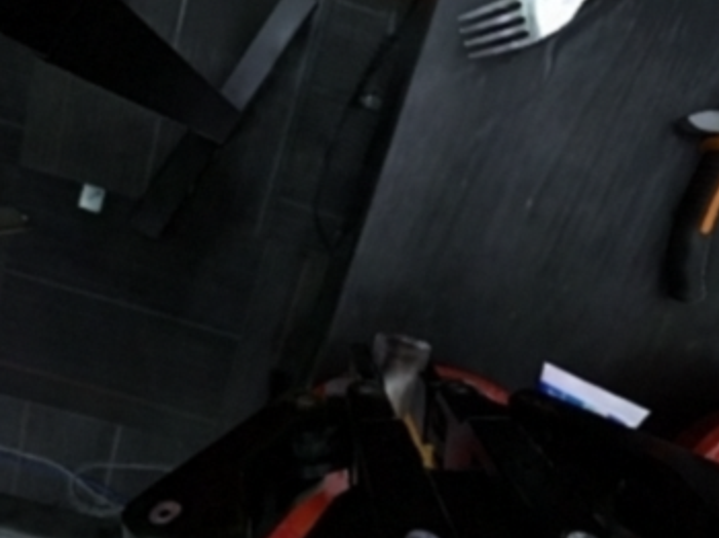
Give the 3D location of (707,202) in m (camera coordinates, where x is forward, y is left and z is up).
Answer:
(0.242, -0.178, 0.035)

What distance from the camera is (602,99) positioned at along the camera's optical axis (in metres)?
0.240

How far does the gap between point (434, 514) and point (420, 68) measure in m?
0.213

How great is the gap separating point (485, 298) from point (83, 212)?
96.4 cm

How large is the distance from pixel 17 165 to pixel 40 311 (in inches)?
13.80

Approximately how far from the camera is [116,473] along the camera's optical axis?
101.2 centimetres

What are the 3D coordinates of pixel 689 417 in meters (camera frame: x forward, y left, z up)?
(0.290, -0.204, -0.095)

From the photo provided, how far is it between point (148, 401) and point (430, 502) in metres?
1.115

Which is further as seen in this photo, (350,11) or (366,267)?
(350,11)

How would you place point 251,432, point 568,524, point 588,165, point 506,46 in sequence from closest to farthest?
point 568,524 → point 251,432 → point 506,46 → point 588,165

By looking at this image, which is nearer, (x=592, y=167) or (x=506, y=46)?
(x=506, y=46)

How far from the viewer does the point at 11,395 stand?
3.054 ft

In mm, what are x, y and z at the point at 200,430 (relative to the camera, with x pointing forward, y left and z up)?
(1018, 430, -427)

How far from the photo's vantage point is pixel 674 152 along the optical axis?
0.826 feet

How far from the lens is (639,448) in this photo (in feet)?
0.334

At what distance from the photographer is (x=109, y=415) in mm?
977

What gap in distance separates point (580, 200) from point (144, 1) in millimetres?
963

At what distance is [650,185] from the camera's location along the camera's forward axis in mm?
254

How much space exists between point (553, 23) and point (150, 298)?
0.958m

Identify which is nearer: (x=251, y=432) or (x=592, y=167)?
(x=251, y=432)

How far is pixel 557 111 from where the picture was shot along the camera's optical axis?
0.782ft

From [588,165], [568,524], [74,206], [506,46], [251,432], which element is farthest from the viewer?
[74,206]

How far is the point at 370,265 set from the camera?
242 mm
